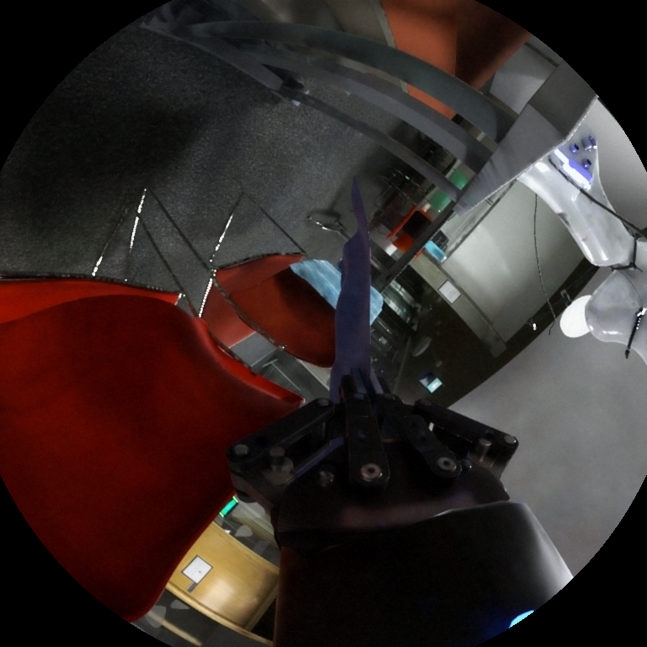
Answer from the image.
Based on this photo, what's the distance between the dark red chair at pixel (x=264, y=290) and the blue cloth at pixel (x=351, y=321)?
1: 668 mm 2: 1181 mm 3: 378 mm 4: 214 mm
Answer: 3
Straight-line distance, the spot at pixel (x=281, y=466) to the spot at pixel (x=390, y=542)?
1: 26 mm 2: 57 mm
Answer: 2
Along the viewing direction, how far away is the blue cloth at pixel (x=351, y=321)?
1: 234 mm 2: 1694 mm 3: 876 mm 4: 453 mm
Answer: 1
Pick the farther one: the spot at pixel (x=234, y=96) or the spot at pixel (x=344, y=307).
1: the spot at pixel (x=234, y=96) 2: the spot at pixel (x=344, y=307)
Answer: 1
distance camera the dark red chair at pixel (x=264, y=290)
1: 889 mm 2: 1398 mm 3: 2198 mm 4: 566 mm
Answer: 4
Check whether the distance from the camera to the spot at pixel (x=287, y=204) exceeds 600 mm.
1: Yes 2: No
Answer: 1
